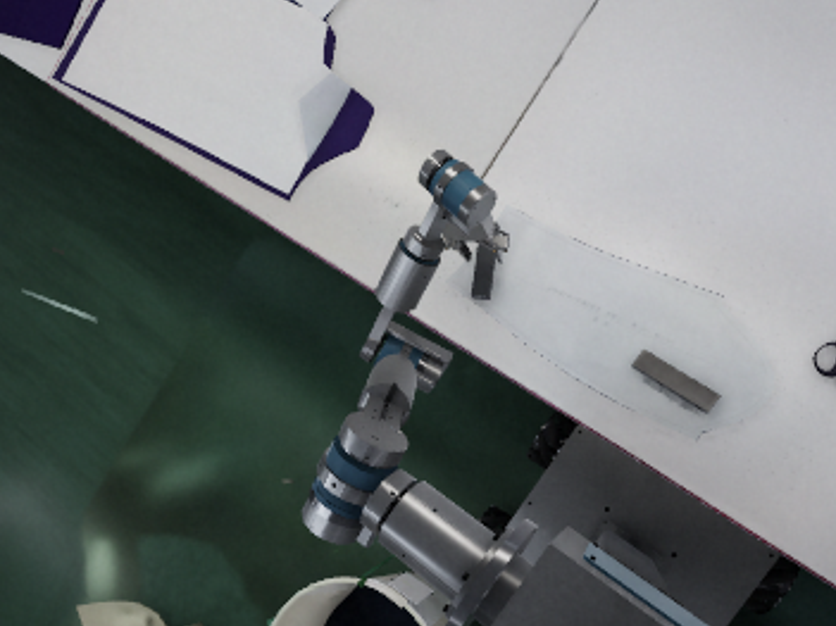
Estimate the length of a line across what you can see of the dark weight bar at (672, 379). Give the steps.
Actual size ≈ 15.2 cm
Endpoints: (636, 357), (714, 405)
Size in the image = sqrt((714 - 636)^2 + (405 - 357)^2) = 92 px
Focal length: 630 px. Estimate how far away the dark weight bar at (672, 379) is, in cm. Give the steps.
Distance from the camera = focal length * actual size / size in the image = 630 * 15.2 / 92 = 104.1 cm
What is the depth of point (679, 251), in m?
1.148
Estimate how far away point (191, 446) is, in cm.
245.3
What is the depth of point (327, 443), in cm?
225.8
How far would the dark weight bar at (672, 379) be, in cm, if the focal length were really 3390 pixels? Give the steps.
Distance from the camera = focal length * actual size / size in the image = 3390 * 15.2 / 92 = 560.1 cm
